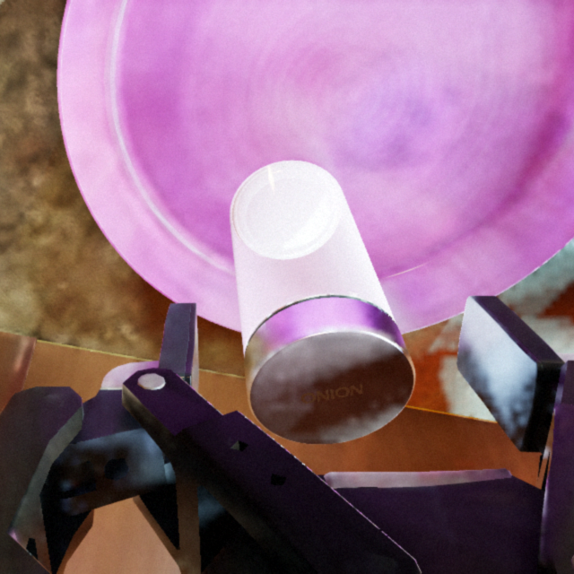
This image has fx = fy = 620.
How much should the claw move across and up or down to aim at the surface at 519,63? Use centimeters. Roughly is fine. Tell me briefly.
7 cm to the right and 6 cm up.
Find the offset of the surface at 505,44 from the fingertip point, expressed in the gripper frame. Use centimeters. Roughly is fine. Tell me briefly.
You'd move 6 cm to the right, 7 cm up and 6 cm forward.
left or right for the jar at 277,268
Tell me briefly.
Going by the photo, left.
Up or down in my own frame, to aim at the jar at 277,268? Tell me briefly.
Go up to aim at the jar at 277,268.
What's the z-distance of the jar at 277,268 from the camera? Use centimeters. Roughly is fine. Tell me briefly.
17 cm.
